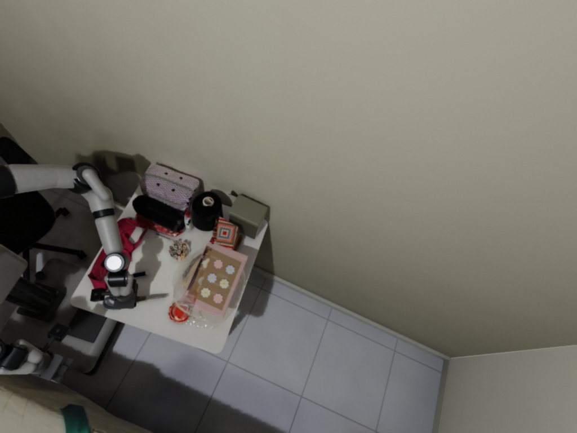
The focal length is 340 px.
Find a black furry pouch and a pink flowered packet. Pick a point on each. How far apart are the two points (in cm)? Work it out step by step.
Black furry pouch: pixel (167, 215), depth ~ 137.6 cm
Pink flowered packet: pixel (213, 271), depth ~ 128.6 cm
Difference across the image ~ 29.4 cm
Depth difference = 137.6 - 128.6 = 9.0 cm
Straight-line distance = sqrt(difference across the image**2 + depth difference**2) = sqrt(29.4**2 + 9.0**2) = 30.7 cm
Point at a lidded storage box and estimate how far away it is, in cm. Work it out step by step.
Pixel: (253, 216)
Opposite edges: (233, 203), (263, 217)
Size in the image = sqrt((263 - 233)**2 + (217 - 203)**2) = 33 px
Real size ~ 13.6 cm
Distance from the camera = focal length * real size / size in the image = 340 * 13.6 / 33 = 140.1 cm
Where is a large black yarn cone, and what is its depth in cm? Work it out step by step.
Pixel: (200, 209)
Opposite edges: (204, 191), (208, 231)
Size in the image = sqrt((208 - 204)**2 + (231 - 191)**2) = 40 px
Real size ~ 17.5 cm
Distance from the camera = focal length * real size / size in the image = 340 * 17.5 / 40 = 148.8 cm
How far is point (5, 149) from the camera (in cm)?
150.0
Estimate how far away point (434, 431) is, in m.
1.983
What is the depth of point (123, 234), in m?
1.388
